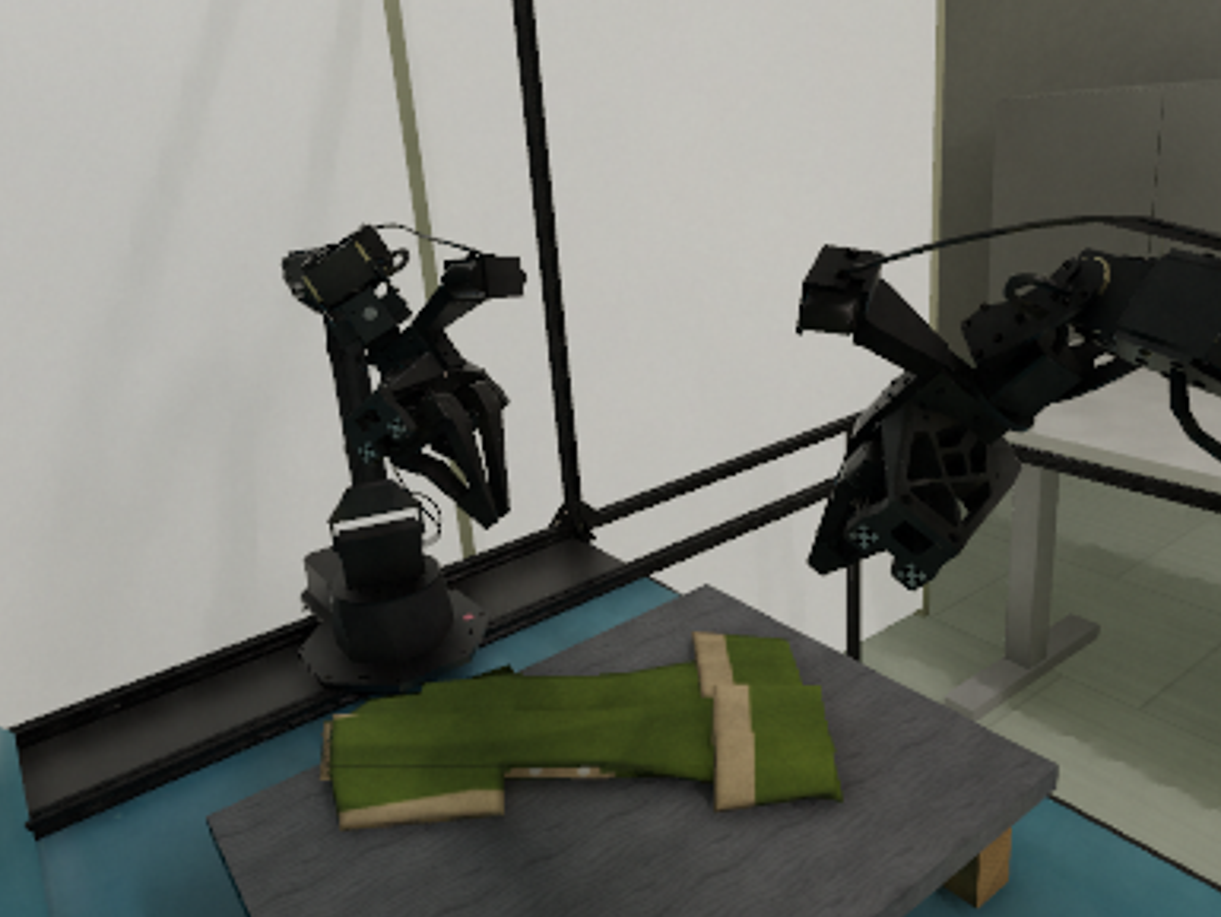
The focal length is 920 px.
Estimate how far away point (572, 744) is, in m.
0.698
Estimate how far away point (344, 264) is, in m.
0.687
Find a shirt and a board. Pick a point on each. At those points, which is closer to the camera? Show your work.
Shirt: pixel (769, 712), depth ≈ 69.1 cm
Board: pixel (632, 899), depth ≈ 57.2 cm
Depths: 57.2 < 69.1
Closer: board
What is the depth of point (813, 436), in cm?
156.0
